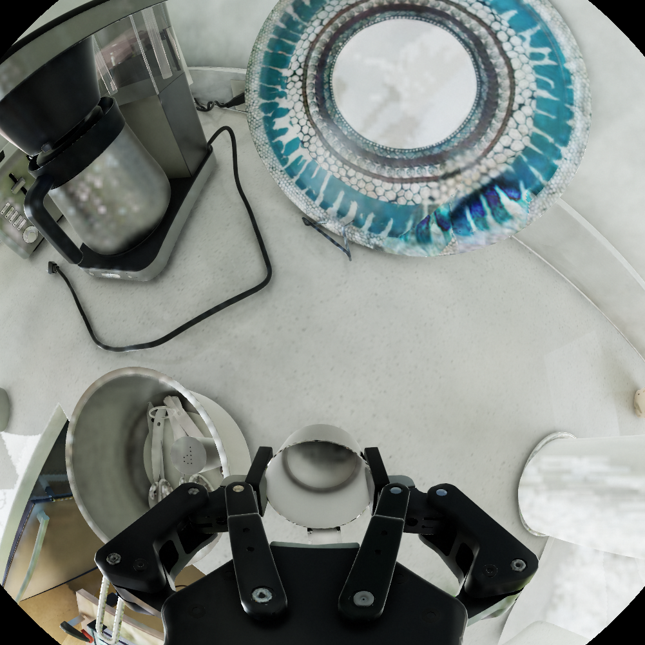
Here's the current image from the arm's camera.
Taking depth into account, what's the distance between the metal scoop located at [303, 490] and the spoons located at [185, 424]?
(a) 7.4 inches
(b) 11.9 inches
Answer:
(a)
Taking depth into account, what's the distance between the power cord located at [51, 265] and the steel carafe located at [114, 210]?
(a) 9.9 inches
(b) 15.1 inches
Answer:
(a)
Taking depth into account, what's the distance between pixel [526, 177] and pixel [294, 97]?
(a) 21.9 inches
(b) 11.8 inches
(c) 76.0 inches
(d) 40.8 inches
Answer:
(b)
